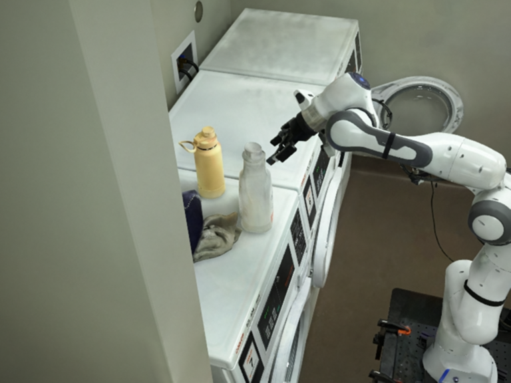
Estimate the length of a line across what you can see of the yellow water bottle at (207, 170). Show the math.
True span ≈ 9.0 cm
Edge pixels: (196, 172), (223, 169)
Span in pixels = √((223 − 196)² + (172 − 169)²) = 27 px
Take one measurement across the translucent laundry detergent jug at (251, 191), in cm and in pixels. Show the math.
True span ≈ 10.4 cm
Edge pixels: (239, 191), (272, 191)
Span in pixels = 272 − 239 = 33 px
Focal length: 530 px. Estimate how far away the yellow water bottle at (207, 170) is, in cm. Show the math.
Distance = focal length × true span / span in pixels = 530 × 9.0 / 27 = 176.7 cm
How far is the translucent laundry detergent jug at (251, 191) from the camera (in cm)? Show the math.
Distance = focal length × true span / span in pixels = 530 × 10.4 / 33 = 167.0 cm
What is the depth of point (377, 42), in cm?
301.7
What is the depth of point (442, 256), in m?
3.073
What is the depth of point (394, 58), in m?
3.049
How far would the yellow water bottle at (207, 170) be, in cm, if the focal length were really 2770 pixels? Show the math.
Distance = focal length × true span / span in pixels = 2770 × 9.0 / 27 = 923.3 cm
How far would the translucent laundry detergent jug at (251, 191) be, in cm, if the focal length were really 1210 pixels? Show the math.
Distance = focal length × true span / span in pixels = 1210 × 10.4 / 33 = 381.3 cm
